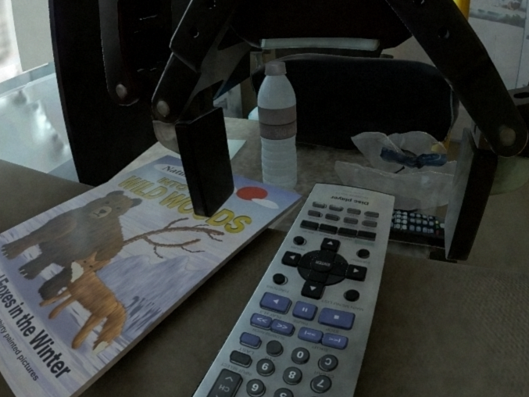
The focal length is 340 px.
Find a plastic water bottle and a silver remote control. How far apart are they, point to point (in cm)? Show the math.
Plastic water bottle: at (280, 134), depth: about 47.0 cm
Silver remote control: at (310, 349), depth: about 11.5 cm
Gap across the image: about 13.1 cm
Depth gap = 47.0 - 11.5 = 35.5 cm
Distance = sqrt(gap across the image^2 + depth gap^2) = sqrt(13.1^2 + 35.5^2) = 37.8 cm
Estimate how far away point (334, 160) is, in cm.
61.8
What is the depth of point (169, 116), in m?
0.100
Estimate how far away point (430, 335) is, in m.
0.144
